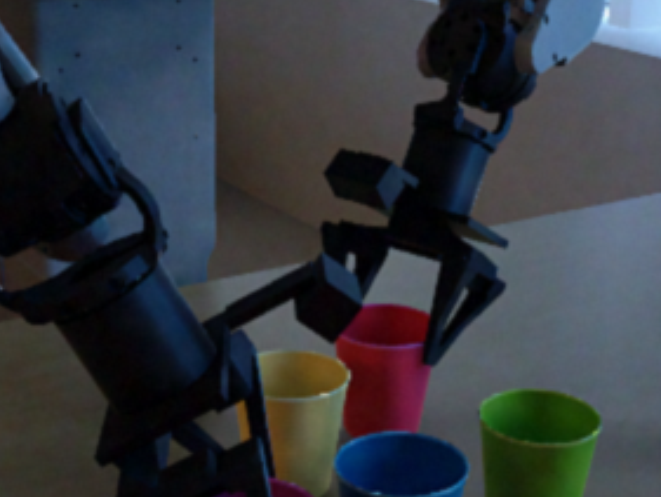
[INFO] point (443,1) compared to point (601,147), nearer: point (443,1)
[INFO] sensor-to-point (415,262) distance (millimetres): 1259
[INFO] camera depth of point (31,5) (millimetres): 1156
